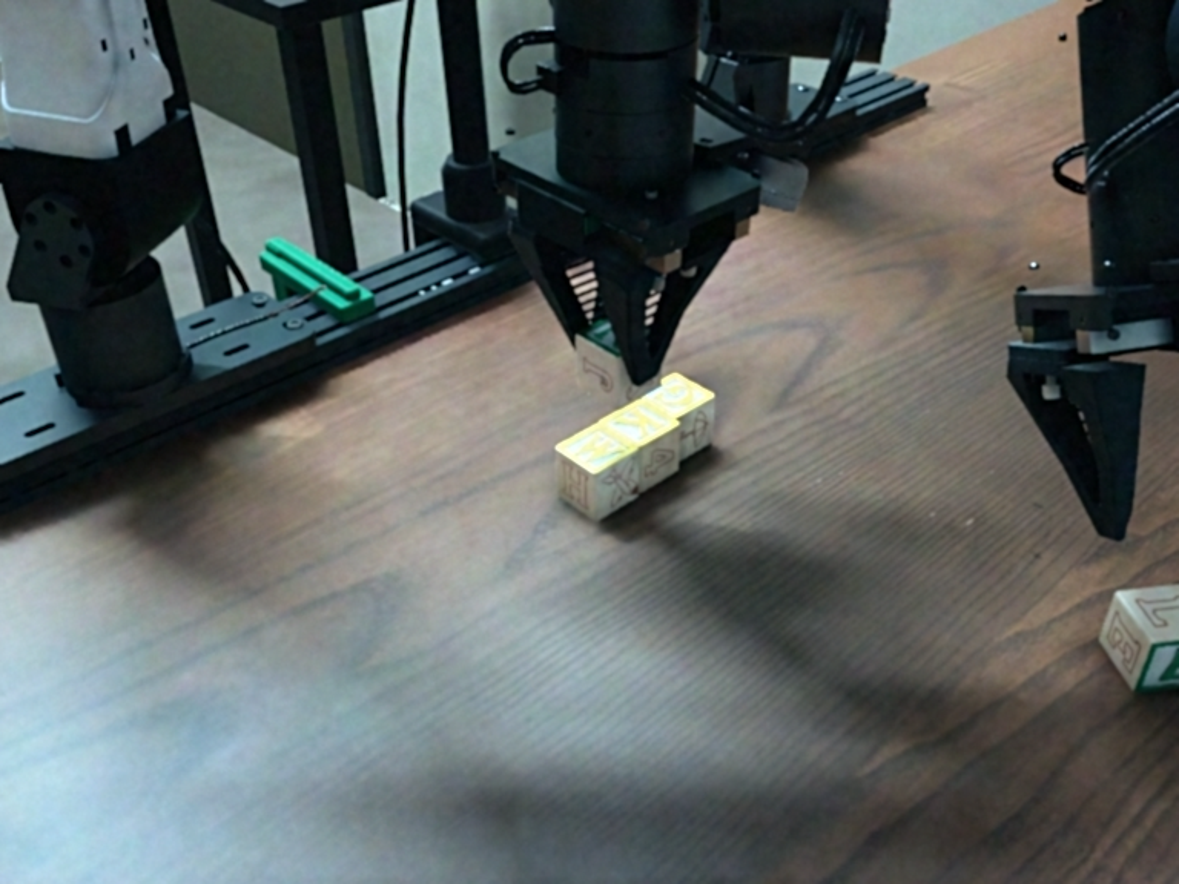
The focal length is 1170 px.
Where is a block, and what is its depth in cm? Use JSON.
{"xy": [608, 369], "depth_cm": 53.0}
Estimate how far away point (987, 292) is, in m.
0.749
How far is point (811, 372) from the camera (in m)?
0.678
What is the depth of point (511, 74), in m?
2.128
